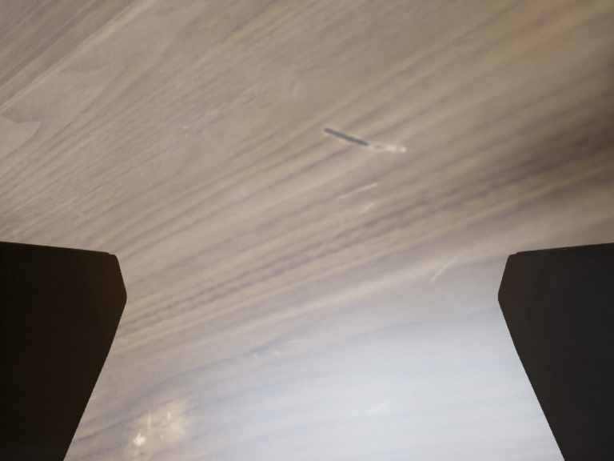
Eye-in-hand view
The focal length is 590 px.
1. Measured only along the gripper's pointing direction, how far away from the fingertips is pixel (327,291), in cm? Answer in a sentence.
Projected onto the approach axis, the distance from the fingertips to pixel (327,291) comes to 9.0 centimeters.
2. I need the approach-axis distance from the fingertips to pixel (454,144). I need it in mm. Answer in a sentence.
Along the tool axis, pixel (454,144) sits beyond the tool tip by 107 millimeters.
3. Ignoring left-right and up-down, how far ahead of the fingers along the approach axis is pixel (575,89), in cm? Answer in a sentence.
Moving straight along its axis, the tool tip reaches the level of pixel (575,89) after 10.1 centimeters.
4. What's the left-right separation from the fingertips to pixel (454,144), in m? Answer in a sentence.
The lateral move that lines the hand up with pixel (454,144) is 0.054 meters to the right.
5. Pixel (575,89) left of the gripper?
no
